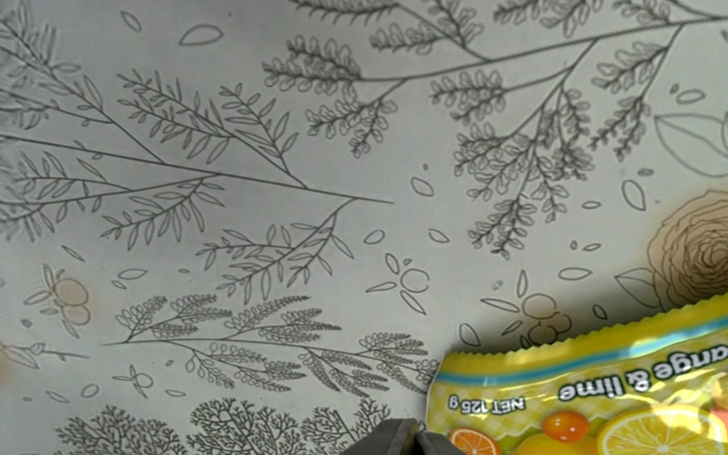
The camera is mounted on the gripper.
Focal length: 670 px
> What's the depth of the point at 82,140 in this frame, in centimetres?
19.2 cm
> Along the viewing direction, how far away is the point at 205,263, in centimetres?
20.3 cm
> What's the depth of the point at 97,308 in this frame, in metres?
0.215 m
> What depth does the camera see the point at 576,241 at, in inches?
7.2 in
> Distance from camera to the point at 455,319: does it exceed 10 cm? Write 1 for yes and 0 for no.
1
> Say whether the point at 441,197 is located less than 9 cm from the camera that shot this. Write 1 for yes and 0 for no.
0
